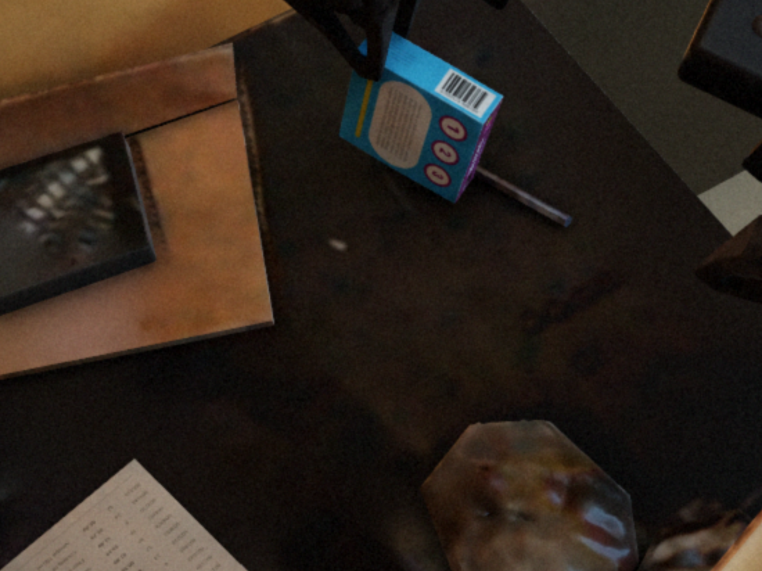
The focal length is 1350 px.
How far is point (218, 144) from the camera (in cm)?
92.0
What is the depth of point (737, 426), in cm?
76.4
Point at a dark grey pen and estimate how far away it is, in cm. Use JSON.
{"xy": [549, 212], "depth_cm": 85.4}
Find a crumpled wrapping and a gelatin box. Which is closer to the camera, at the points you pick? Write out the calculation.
Crumpled wrapping: at (527, 492), depth ≈ 70.0 cm
Gelatin box: at (424, 144), depth ≈ 83.7 cm
Comparison: 70.0 < 83.7
Closer to the camera: crumpled wrapping
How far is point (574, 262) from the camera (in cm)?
83.9
